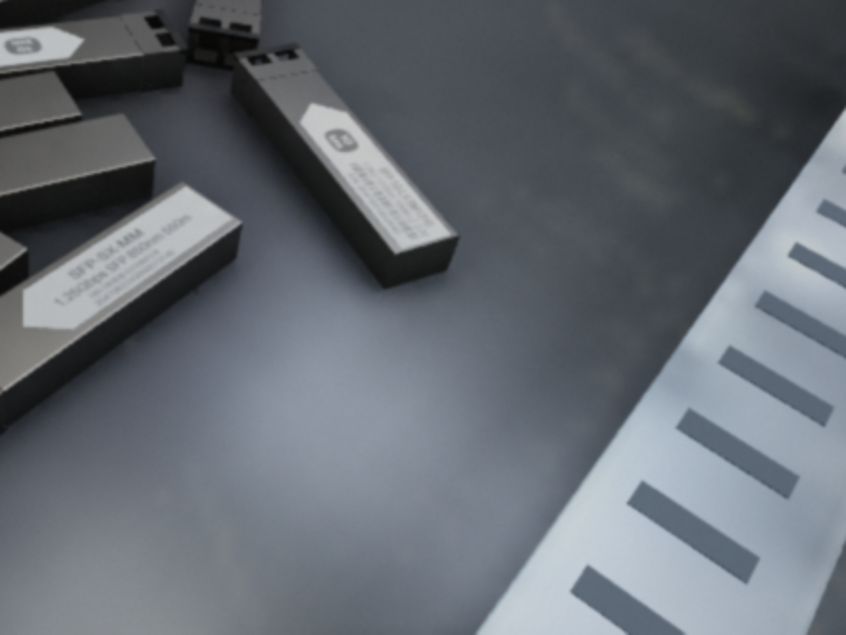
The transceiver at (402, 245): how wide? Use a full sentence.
Measured across, the transceiver at (402, 245) comes to 1.5 centimeters.
